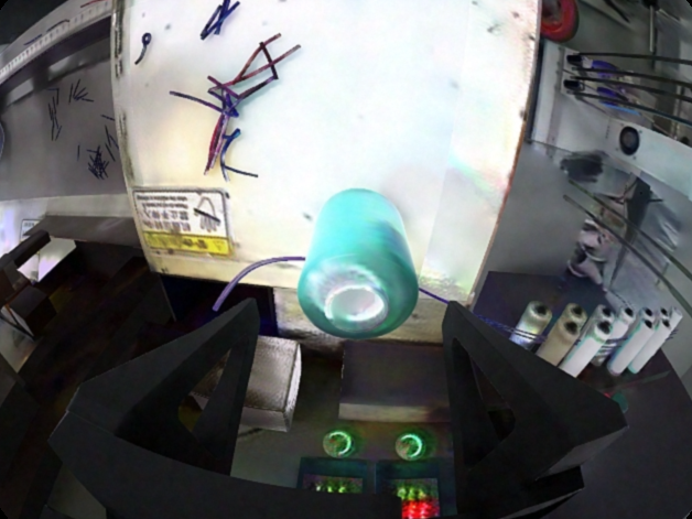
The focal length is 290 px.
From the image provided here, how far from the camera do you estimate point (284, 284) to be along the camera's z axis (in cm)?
20.6

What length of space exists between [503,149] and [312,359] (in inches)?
8.61

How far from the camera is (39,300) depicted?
0.637ft

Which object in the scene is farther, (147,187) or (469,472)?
(147,187)

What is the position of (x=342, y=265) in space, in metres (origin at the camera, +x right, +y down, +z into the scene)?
(-0.001, 0.002, 0.112)

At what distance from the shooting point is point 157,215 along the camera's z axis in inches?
7.06

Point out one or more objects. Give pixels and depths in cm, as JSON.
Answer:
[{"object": "teal cylinder", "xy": [345, 284], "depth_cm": 11.3}, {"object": "row cylinders", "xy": [562, 336], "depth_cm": 16.2}]

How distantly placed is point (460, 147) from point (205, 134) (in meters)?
0.15

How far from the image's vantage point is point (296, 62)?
126mm

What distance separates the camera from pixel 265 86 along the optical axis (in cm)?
13.4

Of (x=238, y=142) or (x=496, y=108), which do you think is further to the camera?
(x=238, y=142)

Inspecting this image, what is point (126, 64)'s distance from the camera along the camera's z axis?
0.12 meters

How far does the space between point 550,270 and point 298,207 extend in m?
1.45

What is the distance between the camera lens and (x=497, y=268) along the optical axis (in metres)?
1.21

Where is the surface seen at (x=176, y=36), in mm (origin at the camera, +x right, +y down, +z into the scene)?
(-97, -127, 114)

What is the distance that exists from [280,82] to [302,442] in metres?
0.23

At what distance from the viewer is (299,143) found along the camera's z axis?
151mm

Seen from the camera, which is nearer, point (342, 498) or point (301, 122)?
point (342, 498)
